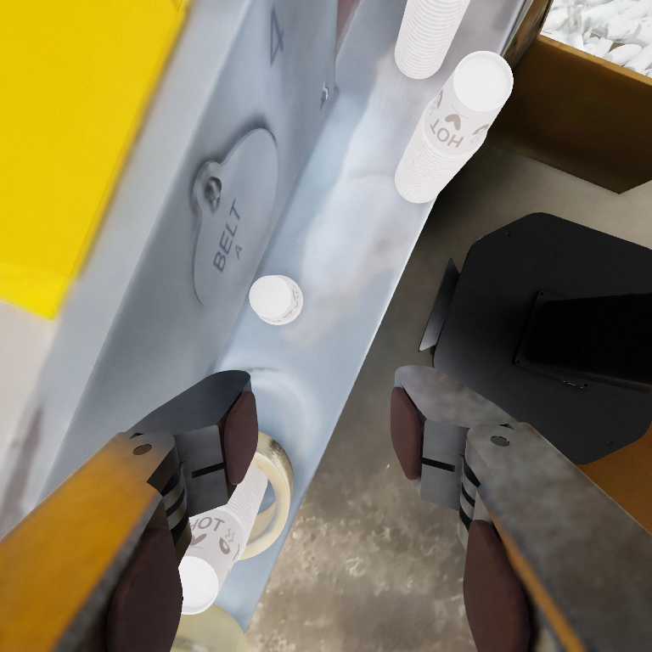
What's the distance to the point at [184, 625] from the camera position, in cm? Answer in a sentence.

Measured from the camera, the point at [184, 625] is 29.5 cm away.

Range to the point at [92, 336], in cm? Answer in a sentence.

The point at [92, 336] appears at a camera distance of 13.4 cm.

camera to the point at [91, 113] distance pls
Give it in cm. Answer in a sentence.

The distance from the camera to the point at [91, 113] is 11.5 cm.

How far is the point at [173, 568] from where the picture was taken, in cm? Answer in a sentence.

The point at [173, 568] is at a depth of 7.7 cm.

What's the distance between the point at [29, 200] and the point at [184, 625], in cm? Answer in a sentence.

The point at [184, 625] lies at a distance from the point at [29, 200] of about 36.8 cm.

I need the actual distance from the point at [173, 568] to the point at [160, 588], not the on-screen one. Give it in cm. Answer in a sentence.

Measured in 3D, the distance from the point at [173, 568] to the point at [160, 588] is 0.6 cm.

